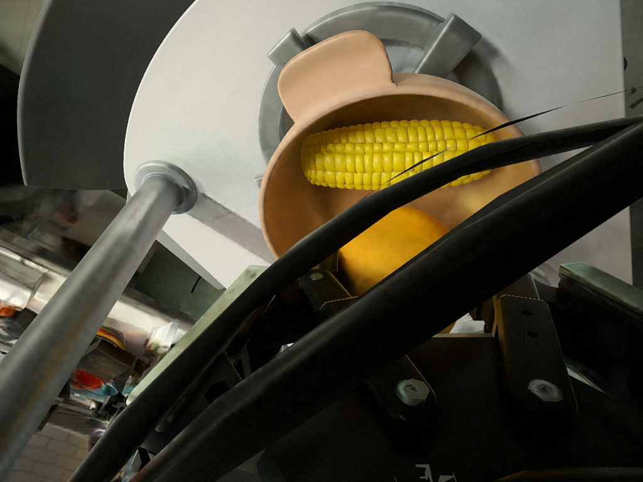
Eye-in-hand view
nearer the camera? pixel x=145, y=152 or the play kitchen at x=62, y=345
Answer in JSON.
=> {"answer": "play kitchen at x=62, y=345"}
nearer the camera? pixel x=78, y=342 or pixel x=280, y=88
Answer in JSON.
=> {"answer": "pixel x=280, y=88"}
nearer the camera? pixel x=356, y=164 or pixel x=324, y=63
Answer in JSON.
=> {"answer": "pixel x=324, y=63"}
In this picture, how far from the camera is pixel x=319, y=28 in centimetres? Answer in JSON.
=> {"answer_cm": 17.1}
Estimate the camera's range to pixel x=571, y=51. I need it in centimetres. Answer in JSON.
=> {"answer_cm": 17.9}
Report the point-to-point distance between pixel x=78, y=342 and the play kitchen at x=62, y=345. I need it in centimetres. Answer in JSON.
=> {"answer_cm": 0.7}
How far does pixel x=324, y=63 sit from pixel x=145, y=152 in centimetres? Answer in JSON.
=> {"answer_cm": 16.5}
